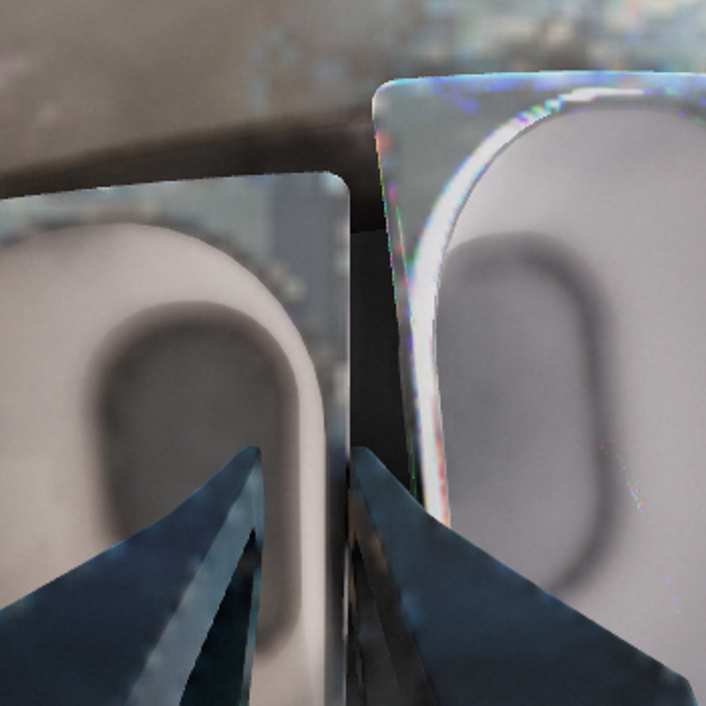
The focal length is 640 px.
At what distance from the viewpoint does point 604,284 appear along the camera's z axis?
0.196m

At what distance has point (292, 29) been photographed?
0.115 metres

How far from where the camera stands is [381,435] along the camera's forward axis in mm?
282

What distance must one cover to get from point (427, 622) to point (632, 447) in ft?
0.556

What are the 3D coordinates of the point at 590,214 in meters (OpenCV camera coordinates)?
(0.068, -0.039, 0.170)

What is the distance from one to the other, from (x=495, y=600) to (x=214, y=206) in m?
0.080

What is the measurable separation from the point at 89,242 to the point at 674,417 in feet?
0.526

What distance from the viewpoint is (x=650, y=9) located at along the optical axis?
0.115 meters

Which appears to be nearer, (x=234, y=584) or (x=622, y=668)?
(x=622, y=668)

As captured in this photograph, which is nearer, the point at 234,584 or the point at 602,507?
the point at 234,584

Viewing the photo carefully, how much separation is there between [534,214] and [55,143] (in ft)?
0.423

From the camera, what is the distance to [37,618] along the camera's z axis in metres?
0.046

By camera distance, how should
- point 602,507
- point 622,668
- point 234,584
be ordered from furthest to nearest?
point 602,507
point 234,584
point 622,668

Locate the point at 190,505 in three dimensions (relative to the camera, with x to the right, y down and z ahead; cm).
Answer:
(-2.0, 1.9, 7.6)

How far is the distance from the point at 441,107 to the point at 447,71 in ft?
0.058

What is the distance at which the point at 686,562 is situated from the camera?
162mm

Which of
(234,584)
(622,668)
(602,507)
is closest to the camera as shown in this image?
(622,668)

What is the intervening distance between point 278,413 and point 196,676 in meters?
0.124

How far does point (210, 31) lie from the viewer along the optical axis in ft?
0.376

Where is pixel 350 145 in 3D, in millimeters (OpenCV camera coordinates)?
(0, -45, 134)

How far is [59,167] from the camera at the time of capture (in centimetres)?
11.6

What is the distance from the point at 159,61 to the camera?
115 mm
